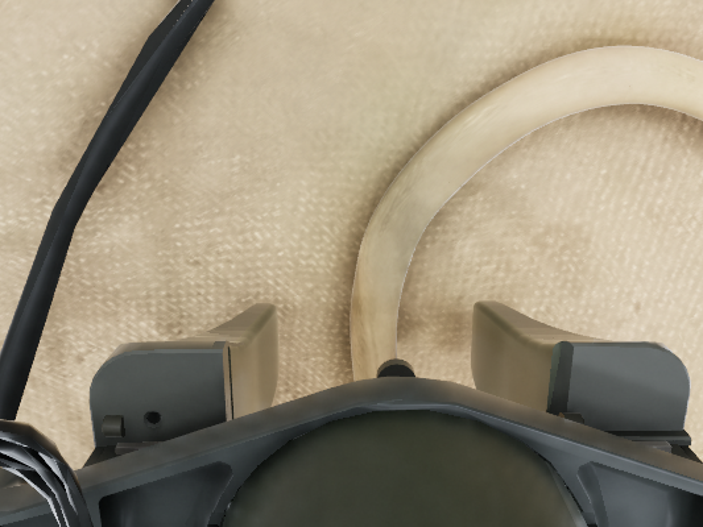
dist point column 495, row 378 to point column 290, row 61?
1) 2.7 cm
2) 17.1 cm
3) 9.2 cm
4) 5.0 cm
3
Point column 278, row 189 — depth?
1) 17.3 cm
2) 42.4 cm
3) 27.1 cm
1
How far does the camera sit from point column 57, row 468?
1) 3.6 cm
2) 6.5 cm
2
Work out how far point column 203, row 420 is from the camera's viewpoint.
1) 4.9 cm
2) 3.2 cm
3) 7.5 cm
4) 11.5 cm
4
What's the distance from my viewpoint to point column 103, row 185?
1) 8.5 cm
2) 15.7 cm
2
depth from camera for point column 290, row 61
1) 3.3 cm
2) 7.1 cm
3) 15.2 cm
3
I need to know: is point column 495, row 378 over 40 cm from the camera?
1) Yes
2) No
2
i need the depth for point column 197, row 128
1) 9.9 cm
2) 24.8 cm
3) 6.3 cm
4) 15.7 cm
4
